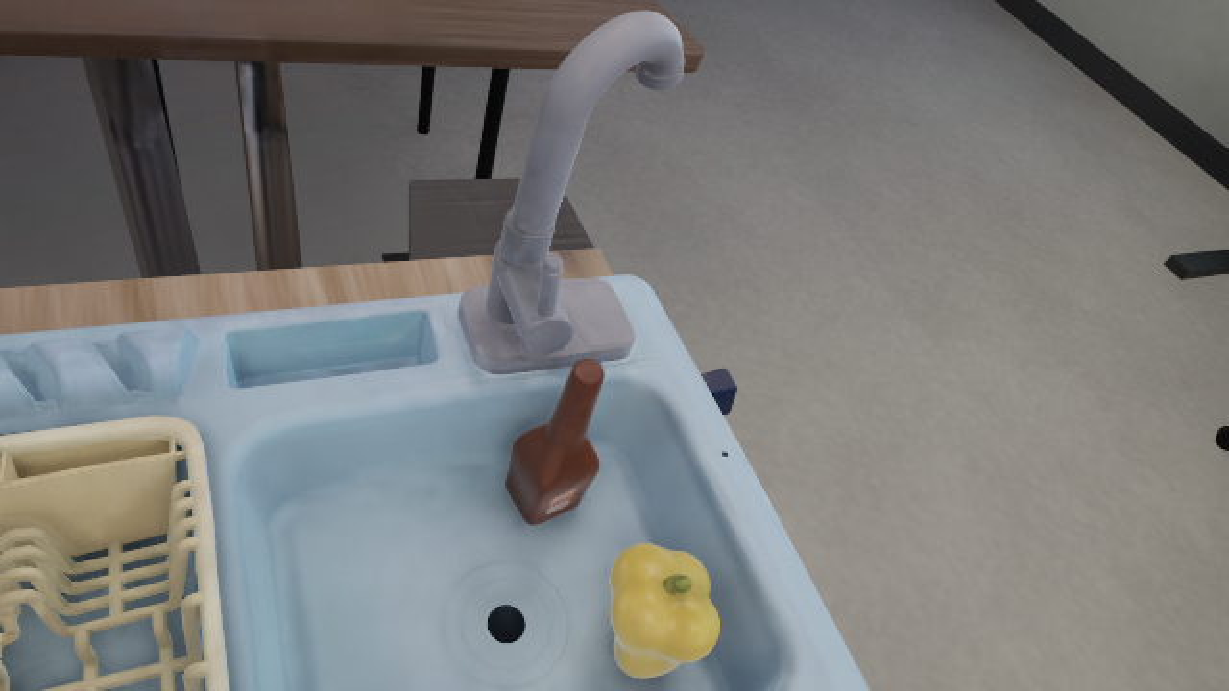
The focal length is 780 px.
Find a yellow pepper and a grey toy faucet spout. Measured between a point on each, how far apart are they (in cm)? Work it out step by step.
Yellow pepper: at (663, 617), depth ≈ 32.2 cm
Grey toy faucet spout: at (659, 70), depth ≈ 35.0 cm
Difference across the image ≈ 23.7 cm
Depth difference = 35.0 - 32.2 = 2.8 cm
Distance = sqrt(difference across the image^2 + depth difference^2) = sqrt(23.7^2 + 2.8^2) = 23.9 cm
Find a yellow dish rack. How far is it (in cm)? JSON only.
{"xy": [48, 517], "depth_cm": 29.9}
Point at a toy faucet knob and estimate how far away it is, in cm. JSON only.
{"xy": [542, 333], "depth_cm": 35.0}
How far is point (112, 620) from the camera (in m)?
0.299
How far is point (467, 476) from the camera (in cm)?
40.3
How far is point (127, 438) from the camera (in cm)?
31.1
